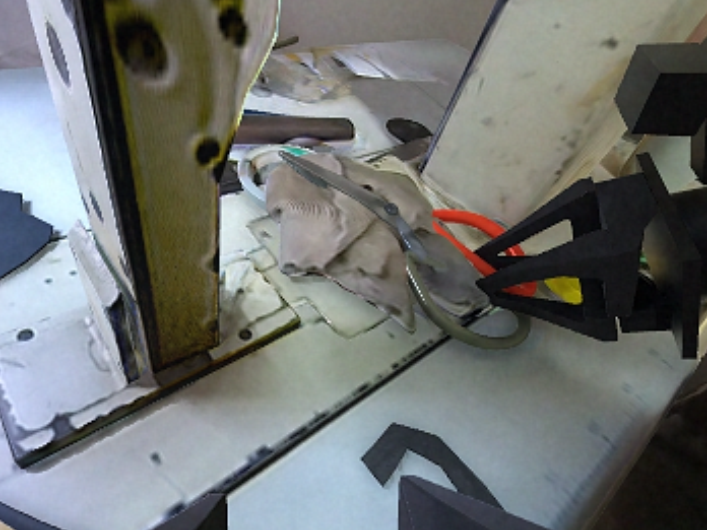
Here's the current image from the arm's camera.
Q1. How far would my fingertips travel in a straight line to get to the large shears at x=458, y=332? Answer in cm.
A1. About 19.1 cm

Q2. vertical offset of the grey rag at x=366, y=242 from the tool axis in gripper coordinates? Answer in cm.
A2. 5.1 cm up

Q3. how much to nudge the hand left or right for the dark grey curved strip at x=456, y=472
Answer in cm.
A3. 7.5 cm to the right

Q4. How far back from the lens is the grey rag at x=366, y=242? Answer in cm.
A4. About 24.6 cm

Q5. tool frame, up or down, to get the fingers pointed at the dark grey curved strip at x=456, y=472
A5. Down

